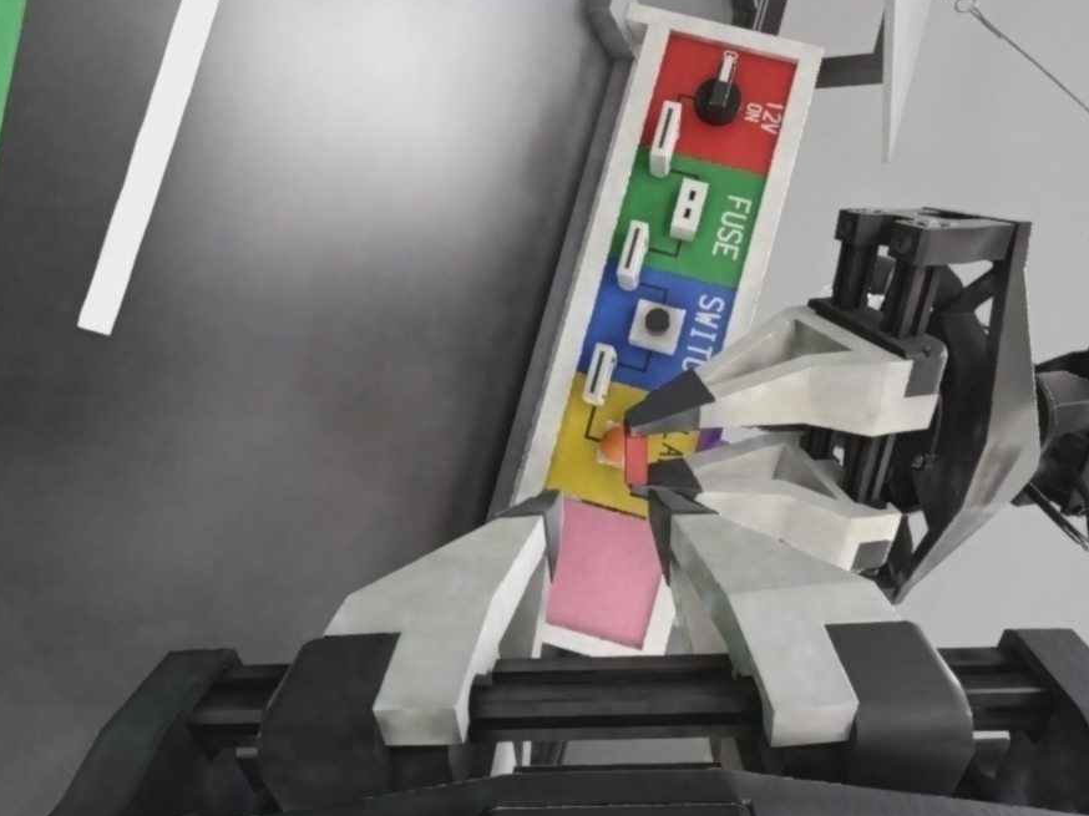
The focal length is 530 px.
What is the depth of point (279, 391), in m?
0.238
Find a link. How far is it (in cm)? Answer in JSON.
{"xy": [667, 142], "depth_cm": 33.6}
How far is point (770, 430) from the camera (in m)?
0.475
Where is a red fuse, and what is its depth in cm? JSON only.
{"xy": [637, 449], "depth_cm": 17.8}
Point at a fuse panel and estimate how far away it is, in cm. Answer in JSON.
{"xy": [720, 198], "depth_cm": 35.8}
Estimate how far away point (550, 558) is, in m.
0.141
